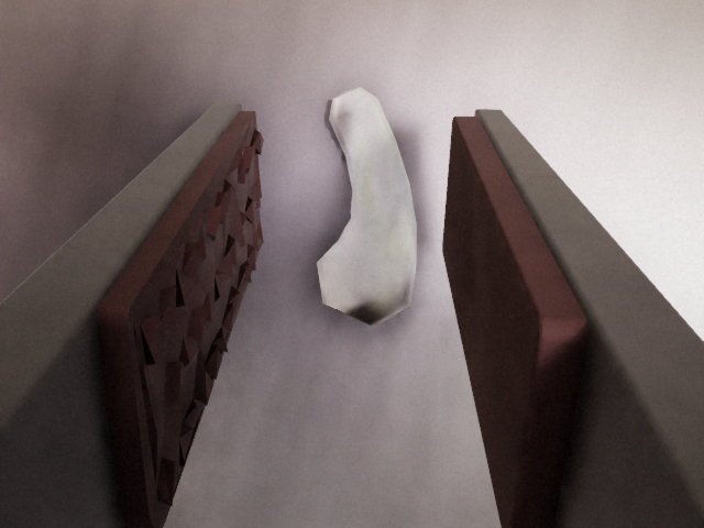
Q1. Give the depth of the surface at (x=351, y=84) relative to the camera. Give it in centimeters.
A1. approx. 12.0 centimetres

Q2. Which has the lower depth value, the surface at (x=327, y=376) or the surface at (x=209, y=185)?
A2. the surface at (x=209, y=185)

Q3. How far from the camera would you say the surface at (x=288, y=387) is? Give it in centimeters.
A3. approx. 12.4 centimetres

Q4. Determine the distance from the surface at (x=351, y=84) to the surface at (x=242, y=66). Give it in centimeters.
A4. approx. 1.9 centimetres

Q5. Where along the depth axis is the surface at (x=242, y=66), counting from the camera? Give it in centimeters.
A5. approx. 12.1 centimetres

